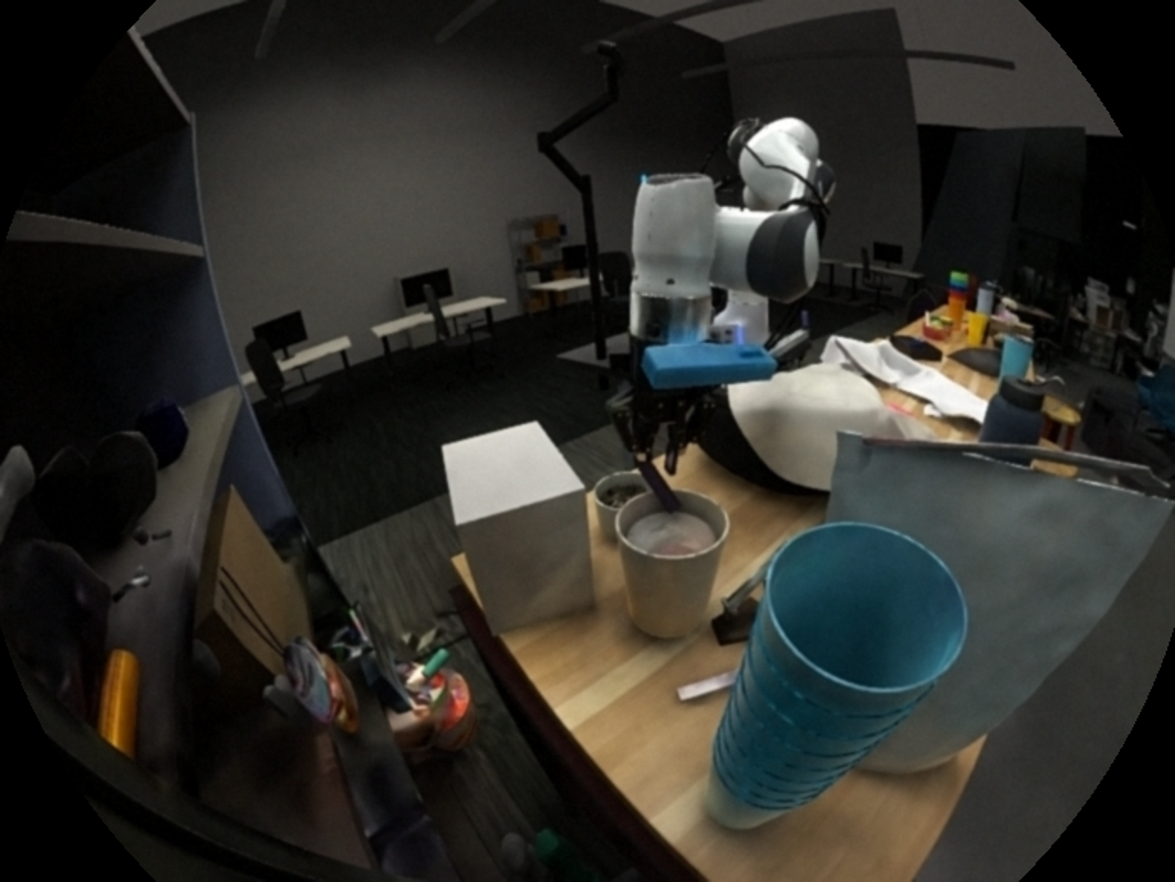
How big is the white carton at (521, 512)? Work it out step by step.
True size ≈ 21.1 cm
Endpoints: (500, 430), (550, 618)
Size in pixels = sqrt((550 - 500)^2 + (618 - 430)^2) = 195 px
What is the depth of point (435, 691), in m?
0.969
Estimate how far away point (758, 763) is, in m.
0.133
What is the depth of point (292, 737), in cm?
44.8
